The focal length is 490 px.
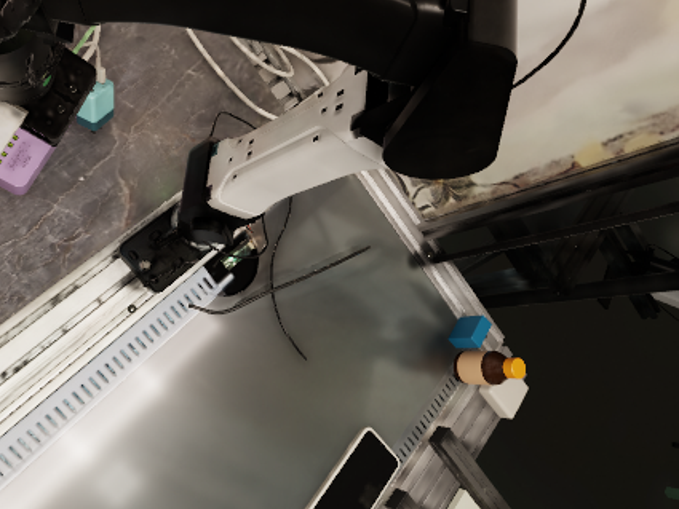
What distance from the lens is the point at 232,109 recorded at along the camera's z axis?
0.665m

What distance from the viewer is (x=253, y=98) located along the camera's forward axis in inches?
27.06

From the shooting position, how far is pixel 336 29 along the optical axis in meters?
0.230

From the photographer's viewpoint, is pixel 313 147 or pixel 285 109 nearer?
pixel 313 147

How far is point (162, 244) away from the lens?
53.5 centimetres

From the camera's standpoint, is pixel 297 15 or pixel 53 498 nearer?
pixel 297 15

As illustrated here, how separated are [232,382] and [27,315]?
0.244m

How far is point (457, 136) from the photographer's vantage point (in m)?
0.275

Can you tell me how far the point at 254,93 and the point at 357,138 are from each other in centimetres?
42.6

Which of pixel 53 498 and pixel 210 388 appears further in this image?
pixel 210 388

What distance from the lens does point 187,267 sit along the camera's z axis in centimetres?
56.6

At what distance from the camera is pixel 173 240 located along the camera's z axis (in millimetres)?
548

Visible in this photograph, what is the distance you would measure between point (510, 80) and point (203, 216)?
32.2cm

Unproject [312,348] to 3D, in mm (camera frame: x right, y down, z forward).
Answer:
(-40, 129, 660)

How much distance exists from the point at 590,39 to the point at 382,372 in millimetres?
466

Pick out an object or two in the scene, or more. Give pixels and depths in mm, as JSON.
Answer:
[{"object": "small blue box", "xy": [464, 334], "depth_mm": 784}]

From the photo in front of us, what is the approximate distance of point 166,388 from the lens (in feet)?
1.770

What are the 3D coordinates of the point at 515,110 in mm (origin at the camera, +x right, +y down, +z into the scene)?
(205, -170, 629)
